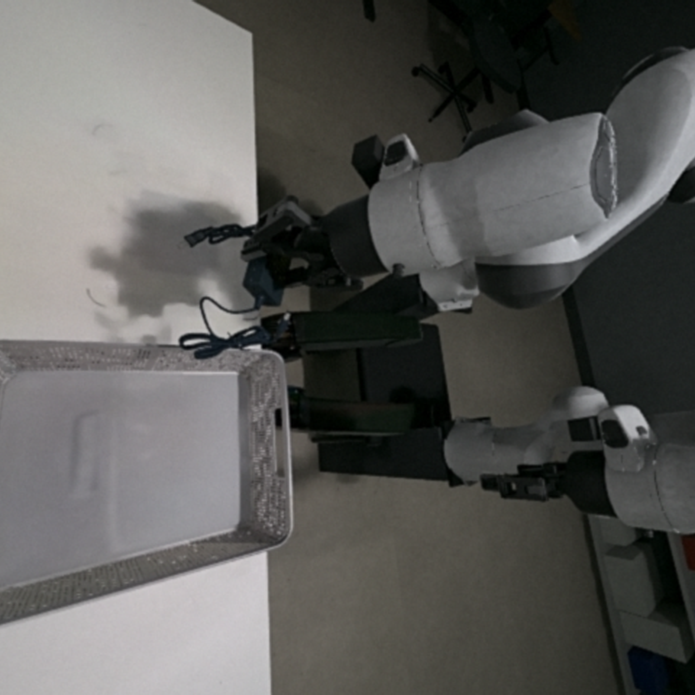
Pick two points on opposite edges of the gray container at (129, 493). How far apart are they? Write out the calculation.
Physical span ≈ 29.7 cm
Edge pixels: (114, 341), (114, 596)
Span in pixels = 596 − 341 = 255 px
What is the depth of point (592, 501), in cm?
41.7
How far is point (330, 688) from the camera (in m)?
1.35
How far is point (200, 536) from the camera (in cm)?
57.2
